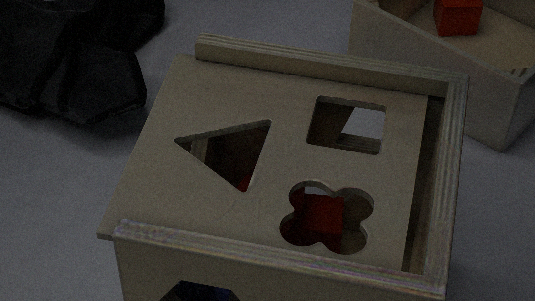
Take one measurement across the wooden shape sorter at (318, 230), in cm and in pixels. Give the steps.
Real size ≈ 15.1 cm
Opposite edges: (106, 207), (451, 245)
Size in pixels = √((451 - 106)² + (245 - 207)²) = 347 px
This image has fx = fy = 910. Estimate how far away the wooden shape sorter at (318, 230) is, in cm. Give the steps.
Depth = focal length × real size / size in pixels = 910 × 15.1 / 347 = 39.6 cm
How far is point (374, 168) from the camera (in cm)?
42.1
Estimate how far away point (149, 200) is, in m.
0.408
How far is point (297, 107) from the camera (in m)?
0.448
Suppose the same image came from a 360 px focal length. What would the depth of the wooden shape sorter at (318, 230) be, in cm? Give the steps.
Depth = focal length × real size / size in pixels = 360 × 15.1 / 347 = 15.7 cm
